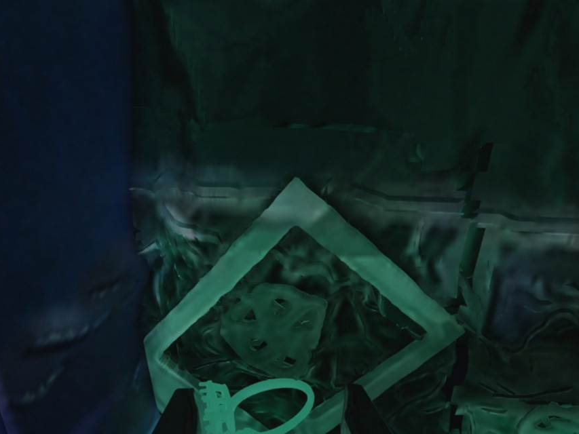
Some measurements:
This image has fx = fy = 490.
required jaw opening for the perforated green slab @ column 267, row 307	2.0 cm
the perforated green slab @ column 267, row 307 distance to camera	10.2 cm
